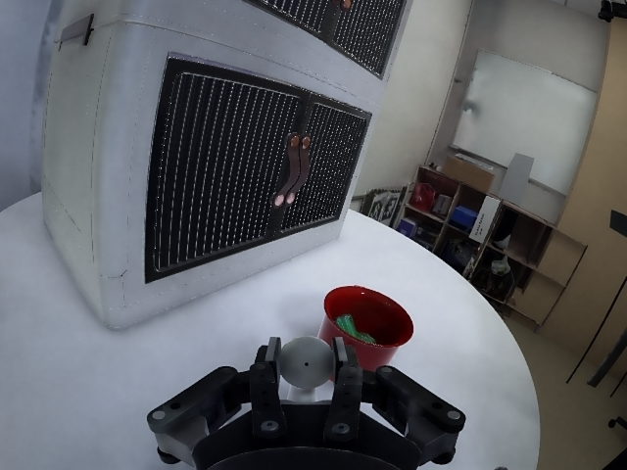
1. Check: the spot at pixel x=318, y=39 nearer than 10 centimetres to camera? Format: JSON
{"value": false}
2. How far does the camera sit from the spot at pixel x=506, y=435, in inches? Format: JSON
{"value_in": 9.5}
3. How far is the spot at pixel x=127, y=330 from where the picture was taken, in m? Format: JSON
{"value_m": 0.259}
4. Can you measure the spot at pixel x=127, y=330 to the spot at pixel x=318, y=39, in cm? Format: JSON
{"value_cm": 37.4}
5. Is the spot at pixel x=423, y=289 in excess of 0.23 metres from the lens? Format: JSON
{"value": true}
